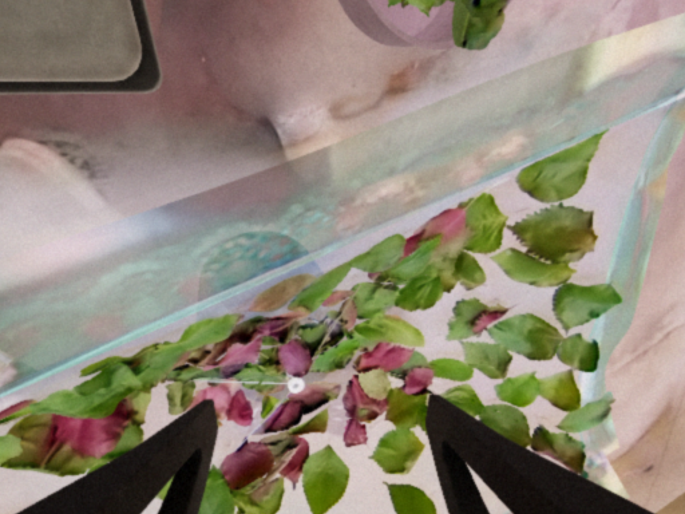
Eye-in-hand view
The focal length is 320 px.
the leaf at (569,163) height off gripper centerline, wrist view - 78 millimeters up
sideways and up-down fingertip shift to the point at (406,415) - 130 millimeters right, then 293 millimeters down
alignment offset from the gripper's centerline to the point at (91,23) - 217 millimeters left, then 204 millimeters up
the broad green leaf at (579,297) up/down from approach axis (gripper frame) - 66 millimeters down
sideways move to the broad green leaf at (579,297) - 296 millimeters right
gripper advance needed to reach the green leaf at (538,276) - 223 millimeters
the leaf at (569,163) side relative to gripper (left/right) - Right
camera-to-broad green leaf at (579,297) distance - 365 millimeters
